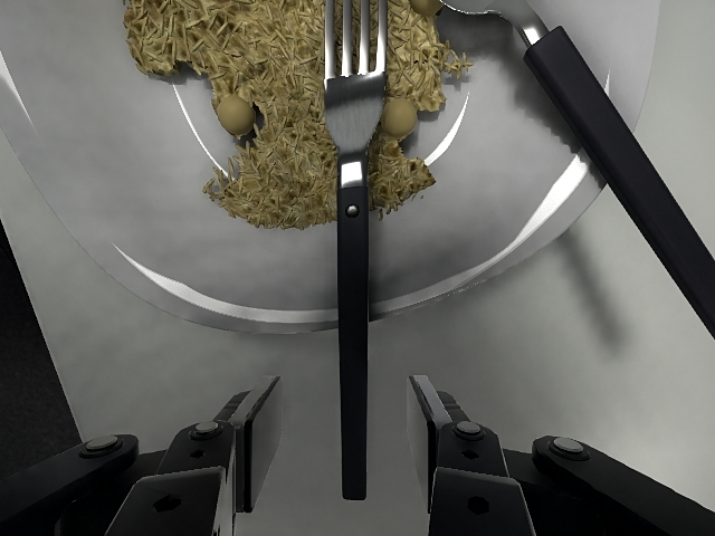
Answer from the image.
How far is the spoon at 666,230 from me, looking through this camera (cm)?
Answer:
10.4 centimeters
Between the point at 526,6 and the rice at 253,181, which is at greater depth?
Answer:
the rice at 253,181
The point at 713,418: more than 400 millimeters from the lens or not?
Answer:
nope
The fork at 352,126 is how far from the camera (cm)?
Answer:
12.1 centimeters
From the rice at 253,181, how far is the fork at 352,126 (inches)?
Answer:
1.9 inches
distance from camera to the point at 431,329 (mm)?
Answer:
169 millimeters
